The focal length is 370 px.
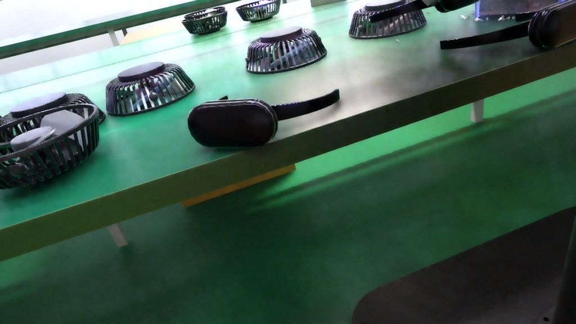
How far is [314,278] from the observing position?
118.8 centimetres

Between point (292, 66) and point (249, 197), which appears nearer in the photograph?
point (292, 66)

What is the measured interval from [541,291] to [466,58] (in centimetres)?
35.8

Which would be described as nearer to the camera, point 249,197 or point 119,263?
point 119,263

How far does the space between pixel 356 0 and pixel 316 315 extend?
0.949 m

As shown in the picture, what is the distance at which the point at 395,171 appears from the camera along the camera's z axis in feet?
5.325

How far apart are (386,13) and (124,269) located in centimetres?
130.2

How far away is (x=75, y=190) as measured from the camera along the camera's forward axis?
36.7cm

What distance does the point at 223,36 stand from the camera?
104.8 cm

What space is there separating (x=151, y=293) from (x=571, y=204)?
1459mm

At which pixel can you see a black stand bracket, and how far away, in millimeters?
[556,30], 427 millimeters

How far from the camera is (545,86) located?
2.058m

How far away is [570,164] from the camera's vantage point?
142.9 centimetres

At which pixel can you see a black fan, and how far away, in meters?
[205, 30], 1.143 meters

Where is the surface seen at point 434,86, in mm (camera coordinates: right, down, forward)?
(165, -85, 417)

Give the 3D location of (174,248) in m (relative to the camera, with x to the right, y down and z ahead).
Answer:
(-0.448, 0.343, 1.460)

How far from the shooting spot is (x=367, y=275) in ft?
3.783

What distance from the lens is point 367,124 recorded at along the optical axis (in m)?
0.402

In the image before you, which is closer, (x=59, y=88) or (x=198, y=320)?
(x=59, y=88)
